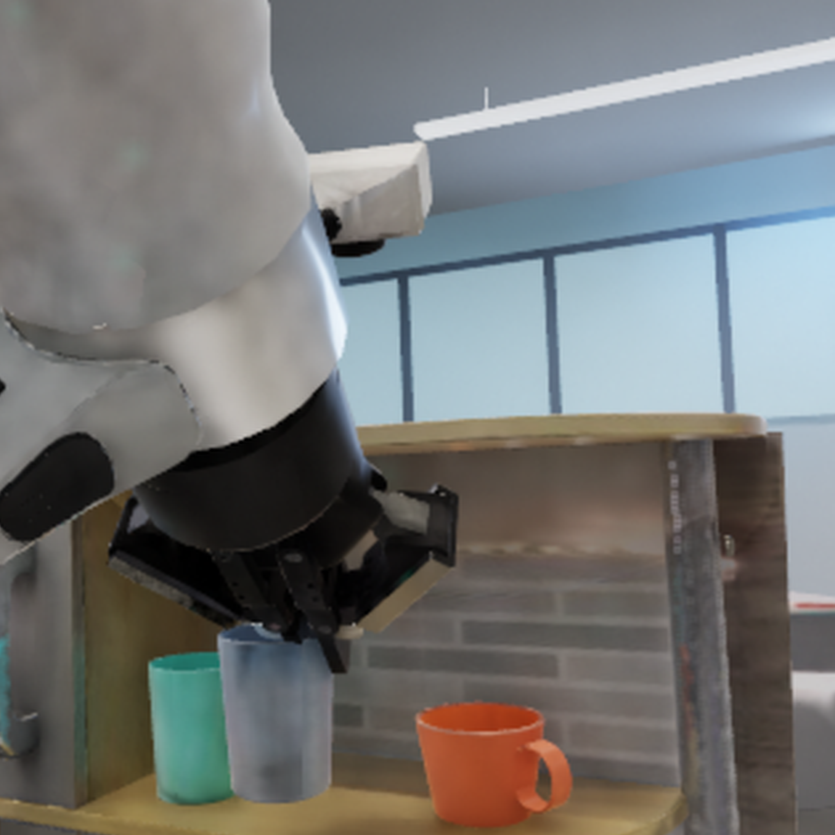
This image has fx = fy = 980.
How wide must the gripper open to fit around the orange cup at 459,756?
Measured across, the orange cup at 459,756 comes to 6.0cm.
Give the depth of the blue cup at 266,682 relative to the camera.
Seen from the camera, the blue cup at 266,682 lies at a depth of 38.7cm.
